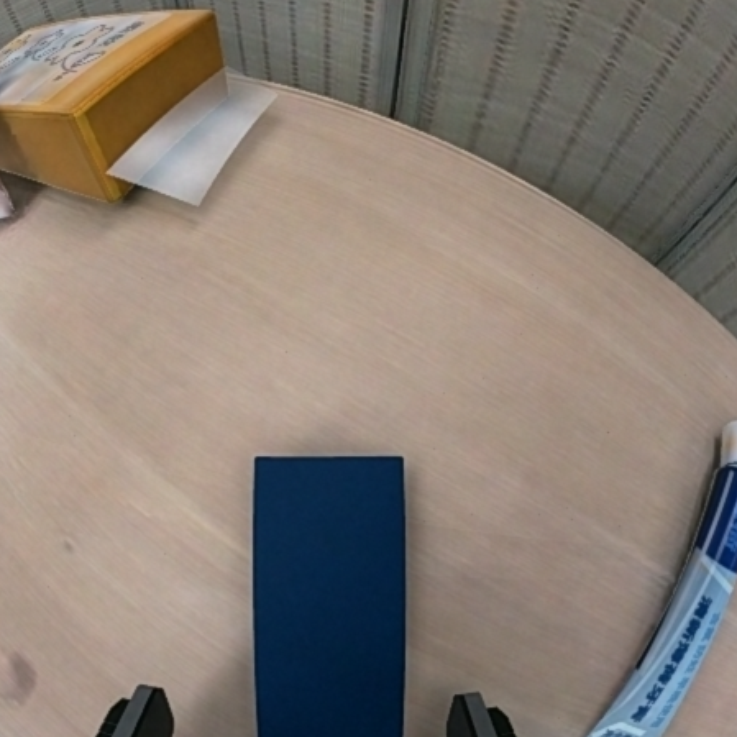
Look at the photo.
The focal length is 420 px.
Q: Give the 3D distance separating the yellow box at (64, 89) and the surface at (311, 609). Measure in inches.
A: 11.3 in.
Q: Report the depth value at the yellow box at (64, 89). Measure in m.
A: 0.160 m.
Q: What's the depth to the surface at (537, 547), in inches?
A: 6.5 in.
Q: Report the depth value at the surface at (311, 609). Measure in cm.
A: 12.1 cm.
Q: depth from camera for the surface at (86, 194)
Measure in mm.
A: 216 mm.
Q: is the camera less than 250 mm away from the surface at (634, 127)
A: No.
